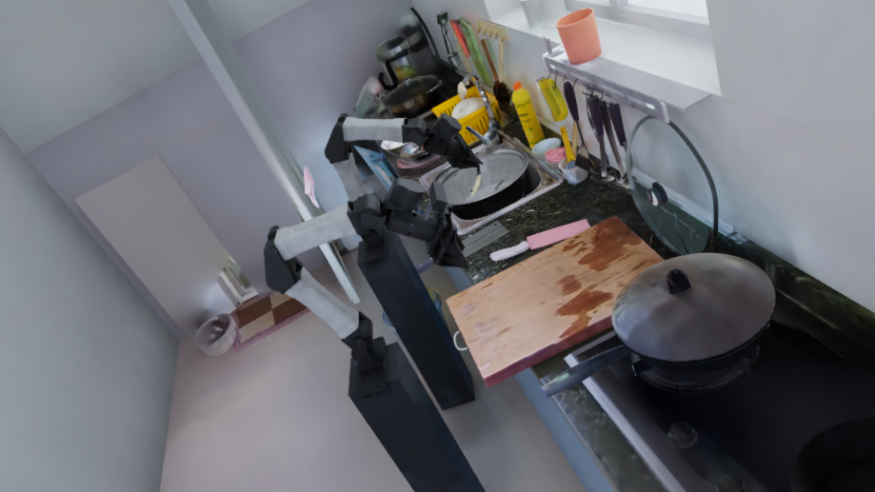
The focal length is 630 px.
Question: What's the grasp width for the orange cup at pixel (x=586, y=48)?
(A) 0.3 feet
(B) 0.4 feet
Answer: A

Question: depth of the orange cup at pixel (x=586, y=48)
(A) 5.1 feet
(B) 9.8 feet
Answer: A

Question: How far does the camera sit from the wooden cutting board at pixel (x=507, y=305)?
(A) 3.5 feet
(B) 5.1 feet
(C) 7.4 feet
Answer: B

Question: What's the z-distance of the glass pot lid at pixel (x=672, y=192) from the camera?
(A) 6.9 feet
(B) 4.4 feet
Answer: B

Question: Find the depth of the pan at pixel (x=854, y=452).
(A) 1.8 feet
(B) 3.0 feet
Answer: B

